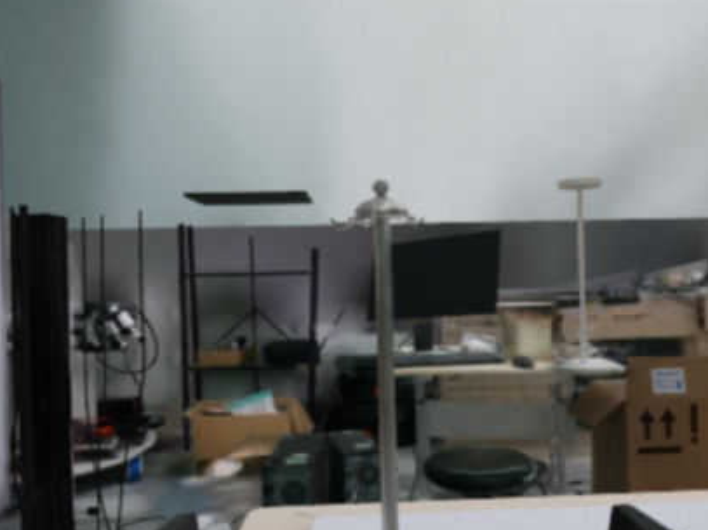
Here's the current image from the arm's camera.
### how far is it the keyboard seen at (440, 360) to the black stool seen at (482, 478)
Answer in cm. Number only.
57.2

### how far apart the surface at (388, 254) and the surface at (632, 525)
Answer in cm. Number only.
55.3

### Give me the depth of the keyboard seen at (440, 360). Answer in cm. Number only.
204.0

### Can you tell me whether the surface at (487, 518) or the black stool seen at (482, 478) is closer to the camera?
surface at (487, 518)

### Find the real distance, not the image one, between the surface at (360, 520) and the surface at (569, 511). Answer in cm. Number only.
28.5

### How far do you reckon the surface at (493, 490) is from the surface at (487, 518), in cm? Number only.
79.1

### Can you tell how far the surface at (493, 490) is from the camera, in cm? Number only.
150.7

